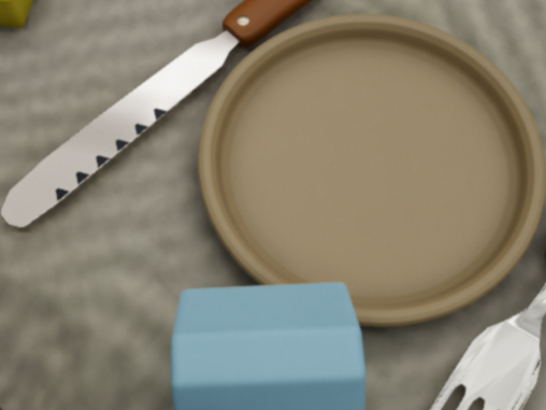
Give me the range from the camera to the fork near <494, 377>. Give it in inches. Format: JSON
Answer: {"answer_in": 9.6}
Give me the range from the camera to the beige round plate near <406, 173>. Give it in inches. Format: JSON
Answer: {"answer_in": 10.7}
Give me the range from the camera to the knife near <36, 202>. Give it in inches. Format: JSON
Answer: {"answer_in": 10.5}
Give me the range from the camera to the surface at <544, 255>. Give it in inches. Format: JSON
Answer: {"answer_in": 10.4}
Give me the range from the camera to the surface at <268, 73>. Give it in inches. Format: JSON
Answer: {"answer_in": 11.3}
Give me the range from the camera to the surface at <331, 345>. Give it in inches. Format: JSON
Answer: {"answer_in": 6.9}
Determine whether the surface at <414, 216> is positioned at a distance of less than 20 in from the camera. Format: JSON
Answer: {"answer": true}
